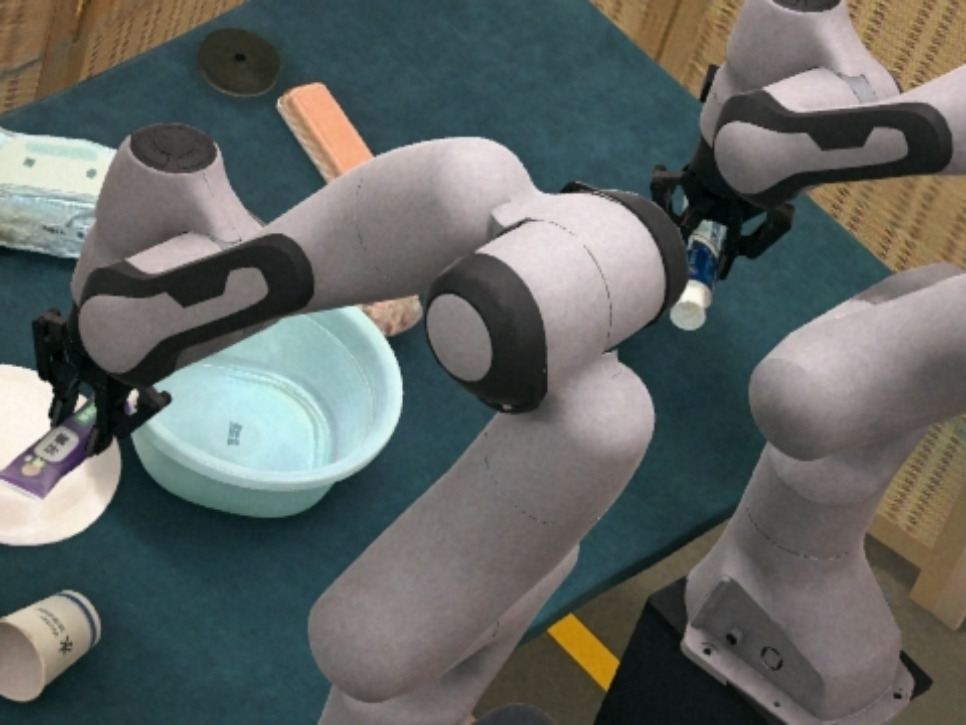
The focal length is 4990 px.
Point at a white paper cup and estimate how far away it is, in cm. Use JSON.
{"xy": [43, 627], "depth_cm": 409.6}
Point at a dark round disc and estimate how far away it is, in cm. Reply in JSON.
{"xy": [238, 65], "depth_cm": 470.1}
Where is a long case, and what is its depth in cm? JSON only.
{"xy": [325, 133], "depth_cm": 465.7}
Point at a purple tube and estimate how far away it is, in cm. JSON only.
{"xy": [33, 462], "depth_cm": 413.0}
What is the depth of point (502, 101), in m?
4.795
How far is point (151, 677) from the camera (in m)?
4.180
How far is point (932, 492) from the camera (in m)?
5.476
